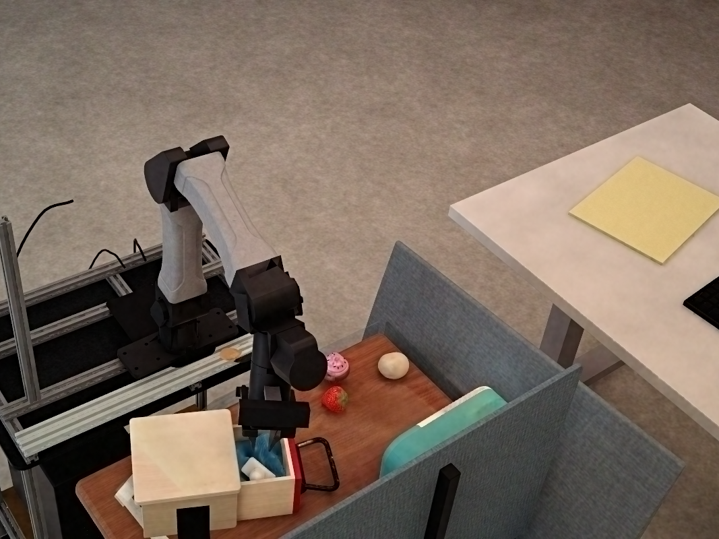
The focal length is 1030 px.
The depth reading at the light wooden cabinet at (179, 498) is 1.4 m.
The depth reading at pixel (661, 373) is 1.7 m.
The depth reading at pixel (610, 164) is 2.2 m.
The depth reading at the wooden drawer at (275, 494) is 1.5 m.
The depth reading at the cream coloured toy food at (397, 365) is 1.7 m.
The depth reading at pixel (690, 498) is 2.5 m.
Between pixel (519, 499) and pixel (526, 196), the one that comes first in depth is pixel (519, 499).
